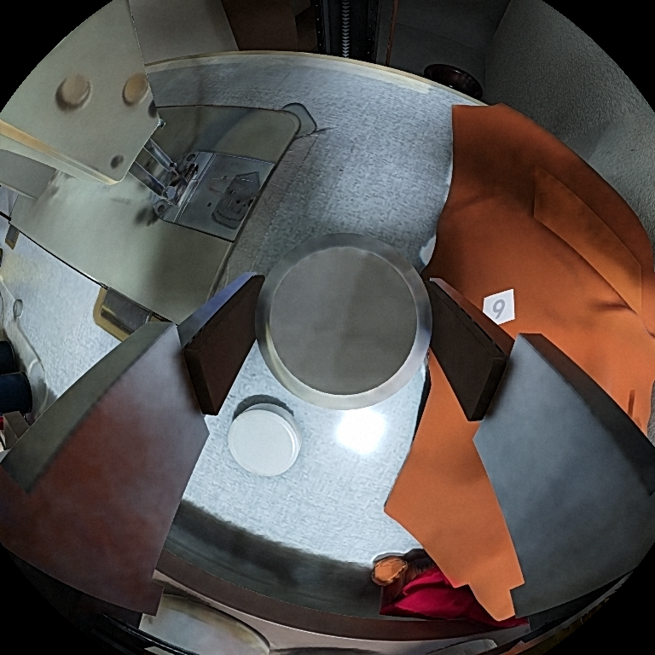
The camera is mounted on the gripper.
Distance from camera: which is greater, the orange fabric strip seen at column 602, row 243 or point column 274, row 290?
The orange fabric strip seen at column 602, row 243
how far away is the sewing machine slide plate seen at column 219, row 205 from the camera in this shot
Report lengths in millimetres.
160 mm
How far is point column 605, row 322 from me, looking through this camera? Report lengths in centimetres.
12.1 cm
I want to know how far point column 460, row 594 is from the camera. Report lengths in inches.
4.1 in
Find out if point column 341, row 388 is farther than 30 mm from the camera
Yes
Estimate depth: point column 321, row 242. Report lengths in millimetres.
69 mm
